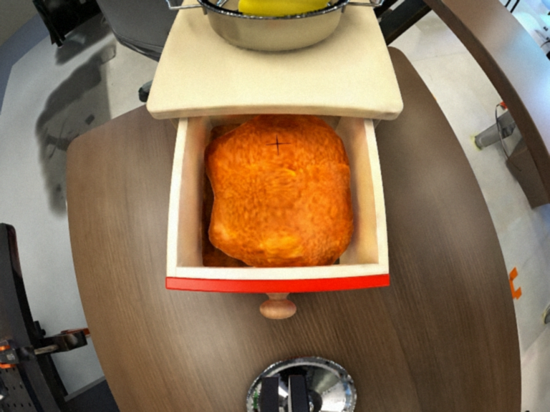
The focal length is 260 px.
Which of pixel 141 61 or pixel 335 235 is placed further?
pixel 141 61

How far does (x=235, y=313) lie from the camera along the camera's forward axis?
20.8 cm

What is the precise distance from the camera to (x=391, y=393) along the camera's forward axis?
0.611 ft

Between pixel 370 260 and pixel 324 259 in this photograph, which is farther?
pixel 324 259

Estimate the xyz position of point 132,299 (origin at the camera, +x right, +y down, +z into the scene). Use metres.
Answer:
(-0.133, 0.087, 0.209)

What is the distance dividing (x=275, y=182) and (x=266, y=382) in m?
0.11

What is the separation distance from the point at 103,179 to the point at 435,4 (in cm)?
36.3

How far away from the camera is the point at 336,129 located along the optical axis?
8.18 inches

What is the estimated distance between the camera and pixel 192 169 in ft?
0.50

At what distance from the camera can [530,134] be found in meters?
0.12

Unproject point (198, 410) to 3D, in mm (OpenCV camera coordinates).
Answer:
(-71, 190, 184)

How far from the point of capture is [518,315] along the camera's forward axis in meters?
0.81

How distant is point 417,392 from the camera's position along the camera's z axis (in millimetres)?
185

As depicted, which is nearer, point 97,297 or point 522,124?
point 522,124

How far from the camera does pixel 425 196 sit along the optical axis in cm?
23.2

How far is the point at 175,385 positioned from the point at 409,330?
22.3 centimetres

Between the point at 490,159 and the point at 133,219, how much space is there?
4.845ft

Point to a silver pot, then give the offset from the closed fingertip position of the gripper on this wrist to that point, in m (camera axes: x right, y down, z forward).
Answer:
[241, 33], offset (-0.023, -0.182, 0.023)
